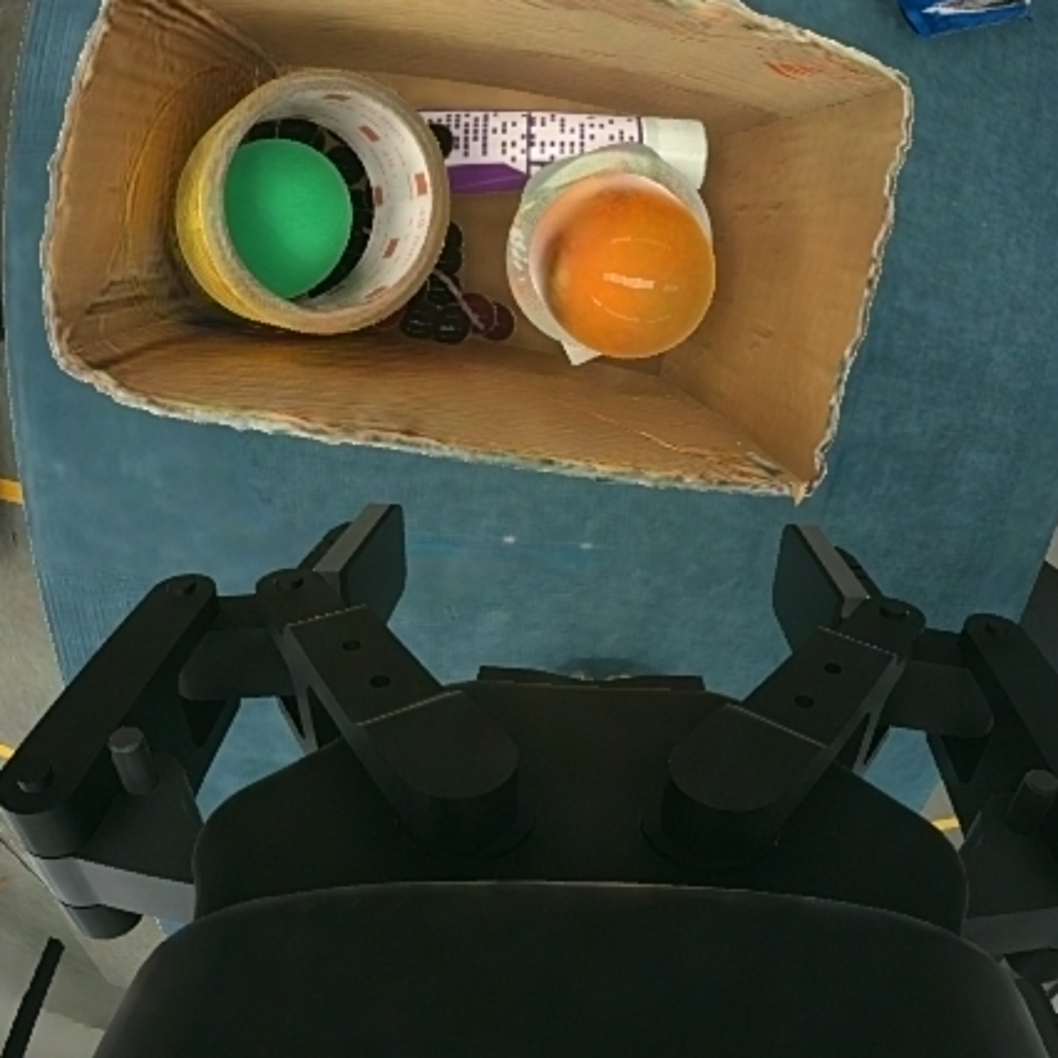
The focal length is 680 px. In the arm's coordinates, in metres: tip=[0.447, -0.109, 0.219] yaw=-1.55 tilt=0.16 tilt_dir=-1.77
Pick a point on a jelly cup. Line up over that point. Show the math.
Jelly cup: pixel (642, 234)
Where the gripper would land: (536, 370)
Gap right in the image ≈ 0.029 m
Gap up in the image ≈ 0.069 m
Image right, in the arm's axes = (cos(yaw), sin(yaw)) = (cos(-1.55), sin(-1.55)) = (0.021, -1.000)
Image up, in the arm's axes = (-sin(yaw), cos(yaw)) = (1.000, 0.021)
Move = gap right * image right + gap up * image up = 0.029 * (0.021, -1.000) + 0.069 * (1.000, 0.021) = (0.070, -0.028) m
New position = tip + move = (0.447, -0.109) + (0.070, -0.028) = (0.517, -0.137) m
Distance to move = sqrt(0.070^2 + (-0.028)^2) = 0.075 m
Lined up before the move (within 0.02 m)? 0.075 >= 0.02, so no
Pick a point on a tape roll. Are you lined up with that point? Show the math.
Tape roll: pixel (398, 132)
Where the gripper would land: (536, 370)
Gap right in the image ≈ -0.057 m
Gap up in the image ≈ 0.104 m
Image right, in the arm's axes = (cos(yaw), sin(yaw)) = (cos(-1.55), sin(-1.55)) = (0.021, -1.000)
Image up, in the arm's axes = (-sin(yaw), cos(yaw)) = (1.000, 0.021)
Move = gap right * image right + gap up * image up = -0.057 * (0.021, -1.000) + 0.104 * (1.000, 0.021) = (0.103, 0.059) m
New position = tip + move = (0.447, -0.109) + (0.103, 0.059) = (0.550, -0.050) m
Distance to move = sqrt(0.103^2 + 0.059^2) = 0.119 m
Lined up (within 0.02 m)? 0.119 >= 0.02, so no
